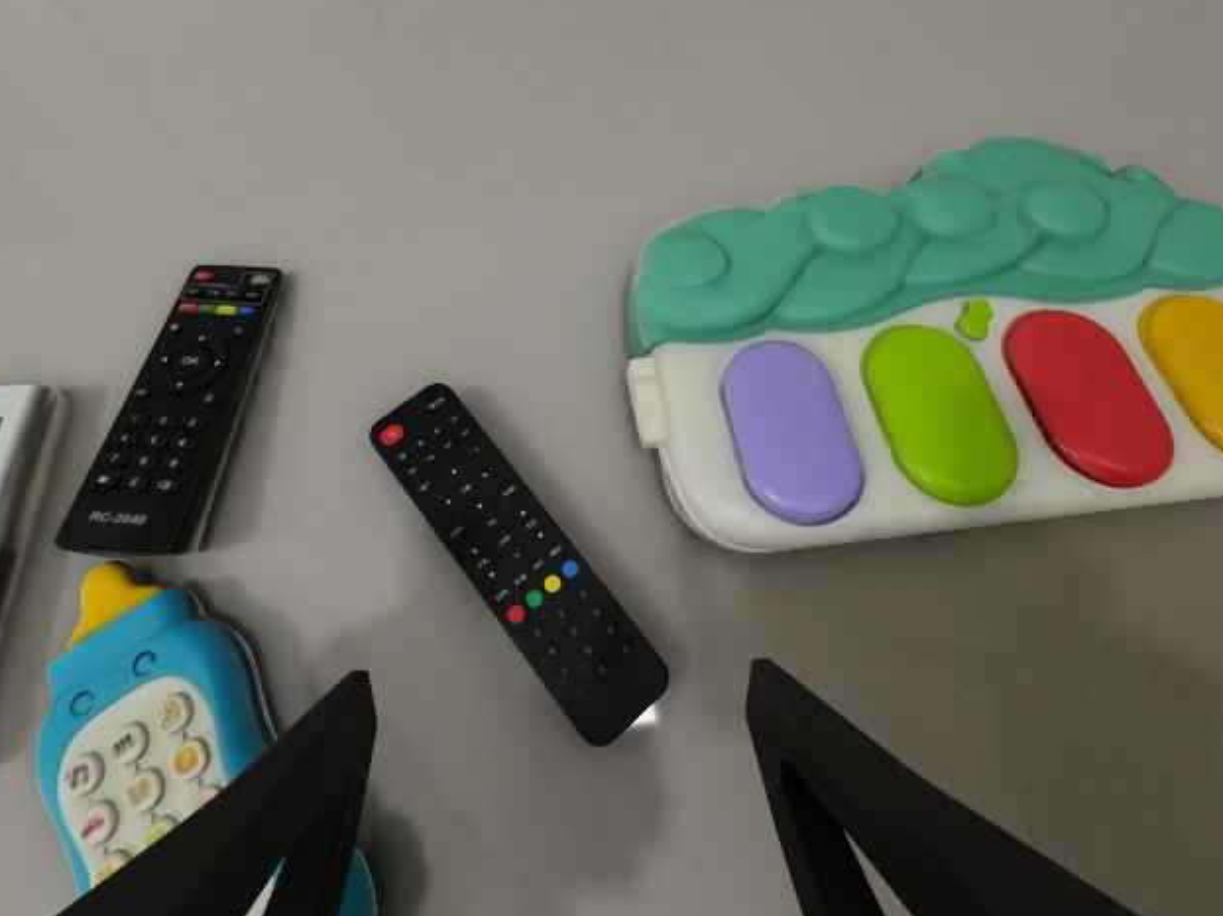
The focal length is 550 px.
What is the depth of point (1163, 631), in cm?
21.8
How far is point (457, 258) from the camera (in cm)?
28.8
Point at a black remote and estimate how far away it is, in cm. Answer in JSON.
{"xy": [565, 622], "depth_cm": 20.4}
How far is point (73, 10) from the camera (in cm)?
36.5
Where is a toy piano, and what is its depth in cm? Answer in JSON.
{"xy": [972, 272], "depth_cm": 24.2}
